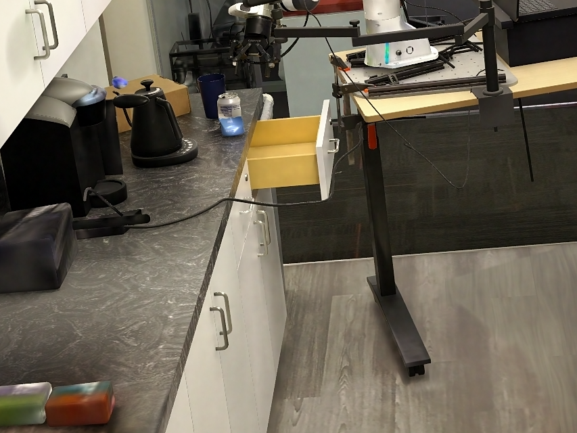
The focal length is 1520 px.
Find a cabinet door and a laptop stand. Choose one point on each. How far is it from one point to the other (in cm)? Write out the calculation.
Cabinet door: pixel (249, 254), depth ≈ 421.7 cm
Laptop stand: pixel (532, 36), depth ≈ 453.2 cm
Gap across the image ≈ 104.8 cm
Depth gap = 453.2 - 421.7 = 31.5 cm
Total distance = sqrt(gap across the image^2 + depth gap^2) = sqrt(104.8^2 + 31.5^2) = 109.4 cm
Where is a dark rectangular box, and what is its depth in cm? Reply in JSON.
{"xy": [26, 265], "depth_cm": 339.9}
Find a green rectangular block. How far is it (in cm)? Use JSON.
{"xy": [15, 409], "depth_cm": 283.0}
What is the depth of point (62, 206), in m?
3.547
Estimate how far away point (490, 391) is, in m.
4.550
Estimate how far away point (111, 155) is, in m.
4.040
